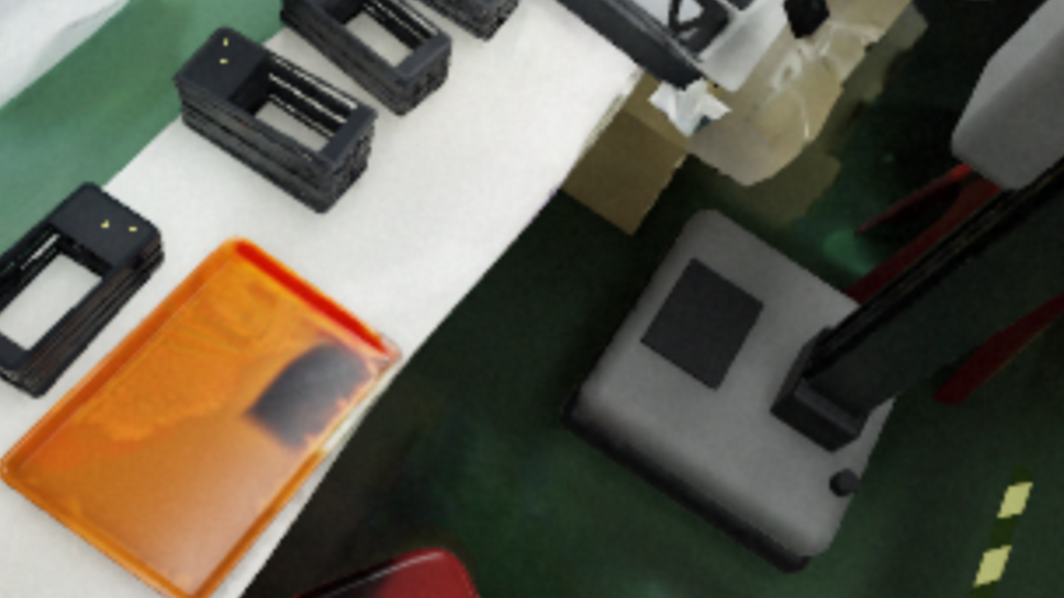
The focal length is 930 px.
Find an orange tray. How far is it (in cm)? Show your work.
Pixel: (204, 361)
Endpoints: (91, 545), (307, 283)
Size in pixels = √((307 − 91)² + (545 − 283)²) = 340 px
Actual size ≈ 27.8 cm
Depth = focal length × actual size / size in pixels = 930 × 27.8 / 340 = 76.0 cm
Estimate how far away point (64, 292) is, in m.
0.784
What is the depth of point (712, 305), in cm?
157.0
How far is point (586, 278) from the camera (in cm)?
176.4
